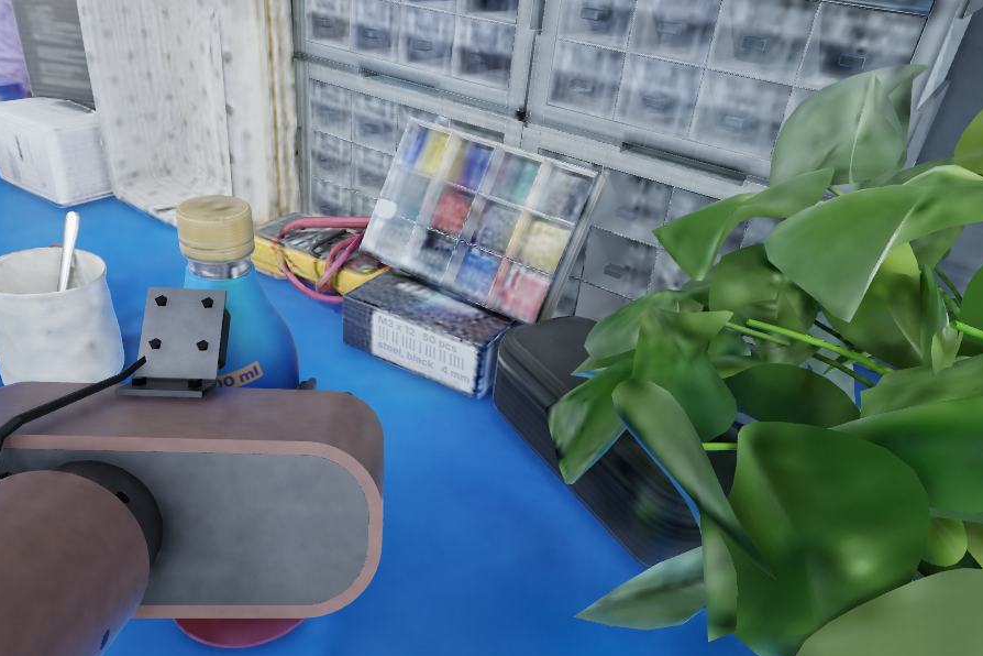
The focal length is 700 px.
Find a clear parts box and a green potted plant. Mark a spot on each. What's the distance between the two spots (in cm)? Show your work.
Clear parts box: at (443, 237), depth ≈ 60.6 cm
Green potted plant: at (942, 522), depth ≈ 25.6 cm
Offset in the image plane ≈ 25.3 cm
Depth offset = 60.6 - 25.6 = 35.0 cm
Straight-line distance = sqrt(offset in the image plane^2 + depth offset^2) = sqrt(25.3^2 + 35.0^2) = 43.2 cm
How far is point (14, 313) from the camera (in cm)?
48.3
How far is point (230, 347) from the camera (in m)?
0.295
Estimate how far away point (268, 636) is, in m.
0.378
